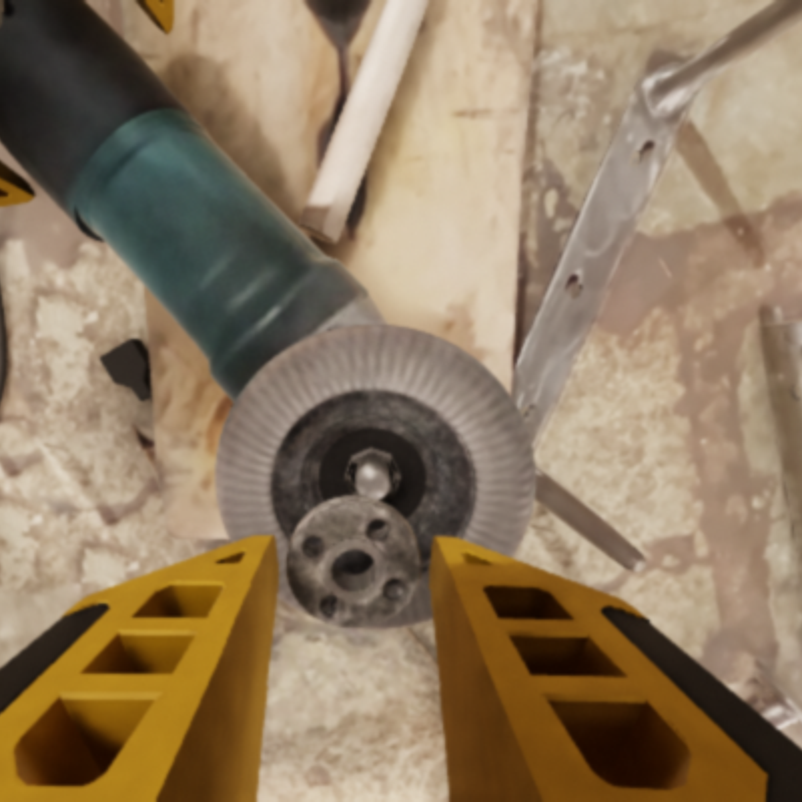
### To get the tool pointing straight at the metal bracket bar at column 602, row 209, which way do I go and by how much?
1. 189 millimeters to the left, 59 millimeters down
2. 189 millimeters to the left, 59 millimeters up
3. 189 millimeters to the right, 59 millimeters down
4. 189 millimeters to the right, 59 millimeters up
4

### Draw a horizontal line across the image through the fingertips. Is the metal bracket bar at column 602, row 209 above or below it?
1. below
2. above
2

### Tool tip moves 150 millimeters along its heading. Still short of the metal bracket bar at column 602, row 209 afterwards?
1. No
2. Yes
2

